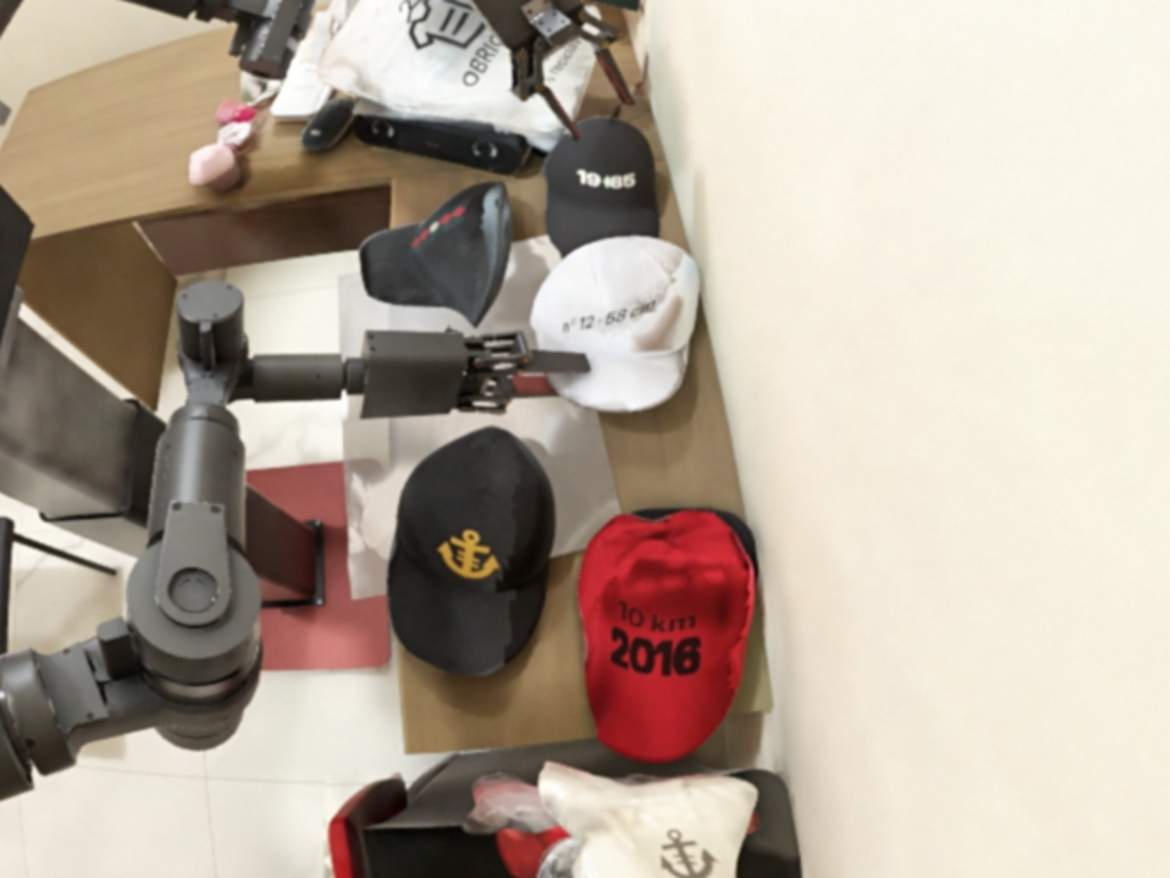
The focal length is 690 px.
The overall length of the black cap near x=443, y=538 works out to 24cm.
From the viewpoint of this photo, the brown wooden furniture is 93cm away.
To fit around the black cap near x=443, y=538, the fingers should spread 16cm.
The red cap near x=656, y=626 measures 16cm across.
